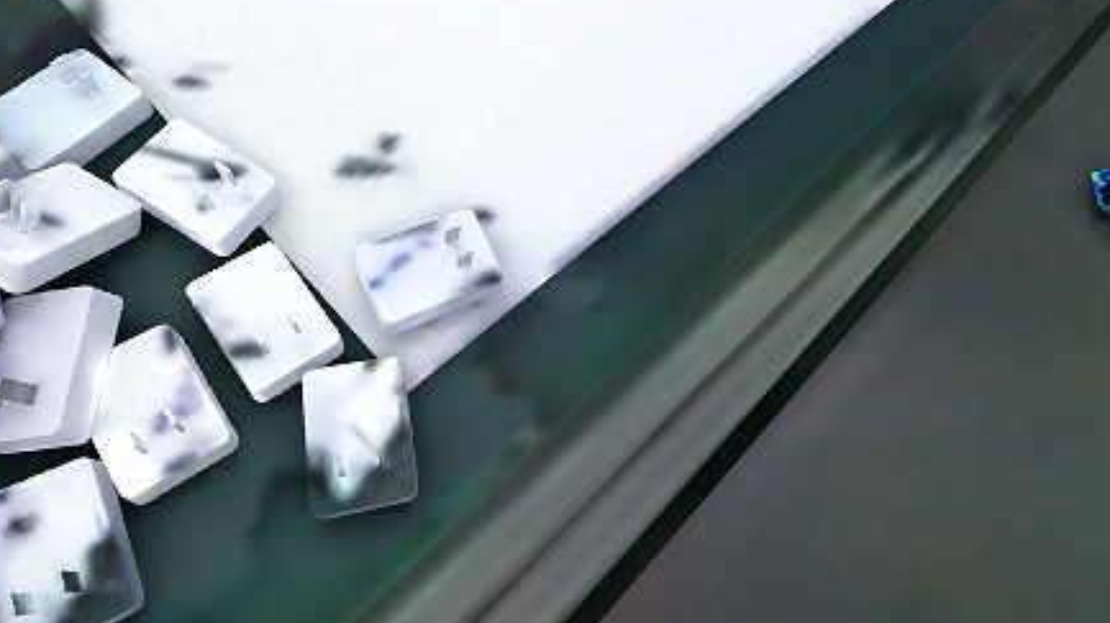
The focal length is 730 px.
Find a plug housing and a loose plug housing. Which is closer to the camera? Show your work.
Plug housing: at (42, 108), depth ≈ 30.2 cm
Loose plug housing: at (57, 544), depth ≈ 23.9 cm
Depths: 23.9 < 30.2
Closer to the camera: loose plug housing
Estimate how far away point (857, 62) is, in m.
0.457
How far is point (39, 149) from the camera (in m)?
0.294
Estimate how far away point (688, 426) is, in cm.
32.2
